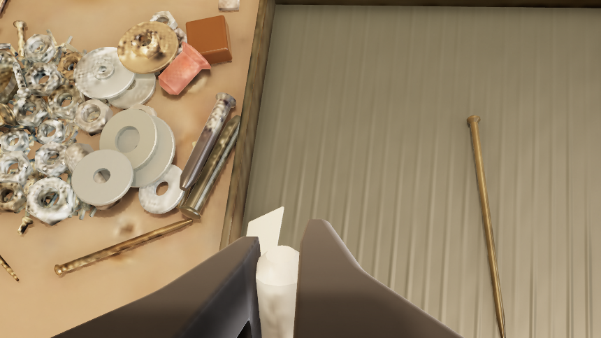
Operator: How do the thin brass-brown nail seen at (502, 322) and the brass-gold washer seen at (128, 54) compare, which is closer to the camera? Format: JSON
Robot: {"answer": "thin brass-brown nail"}
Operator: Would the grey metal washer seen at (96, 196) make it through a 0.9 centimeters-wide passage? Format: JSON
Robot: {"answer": false}
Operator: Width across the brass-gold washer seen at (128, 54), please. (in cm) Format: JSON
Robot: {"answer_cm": 2.3}
